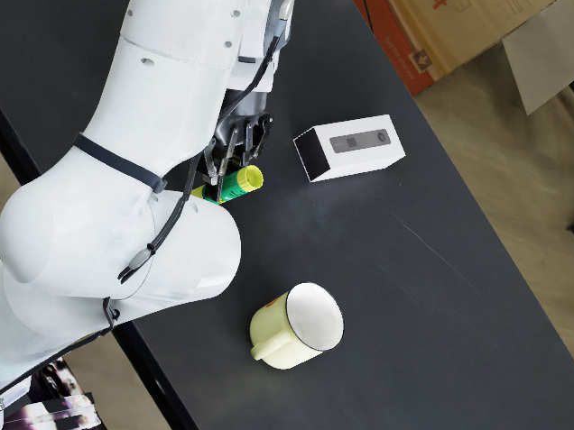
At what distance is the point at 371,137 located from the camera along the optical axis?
278.6cm

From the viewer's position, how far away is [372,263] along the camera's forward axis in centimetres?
275.5

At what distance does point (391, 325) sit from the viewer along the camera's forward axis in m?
2.73

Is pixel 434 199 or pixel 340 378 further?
pixel 434 199

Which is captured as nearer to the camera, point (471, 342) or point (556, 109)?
point (471, 342)

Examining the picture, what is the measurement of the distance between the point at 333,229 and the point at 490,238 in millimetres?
309

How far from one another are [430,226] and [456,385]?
0.24 m

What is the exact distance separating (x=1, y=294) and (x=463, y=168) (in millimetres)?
2241

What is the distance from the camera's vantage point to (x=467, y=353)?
9.201 feet

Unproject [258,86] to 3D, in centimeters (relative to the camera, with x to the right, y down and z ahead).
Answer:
(-3.4, -15.1, 236.1)

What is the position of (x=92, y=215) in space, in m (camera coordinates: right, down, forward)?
(-0.177, 0.001, 1.824)

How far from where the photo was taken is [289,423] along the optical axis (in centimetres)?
254.2

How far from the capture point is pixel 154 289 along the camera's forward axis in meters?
1.90

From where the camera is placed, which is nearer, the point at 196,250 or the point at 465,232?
the point at 196,250

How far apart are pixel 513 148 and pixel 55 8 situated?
6.032ft

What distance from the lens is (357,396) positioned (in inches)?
103.85

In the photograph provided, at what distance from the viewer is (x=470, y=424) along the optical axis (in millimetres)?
2753

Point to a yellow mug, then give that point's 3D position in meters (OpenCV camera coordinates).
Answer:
[284,329], at (-0.003, 0.143, 2.500)
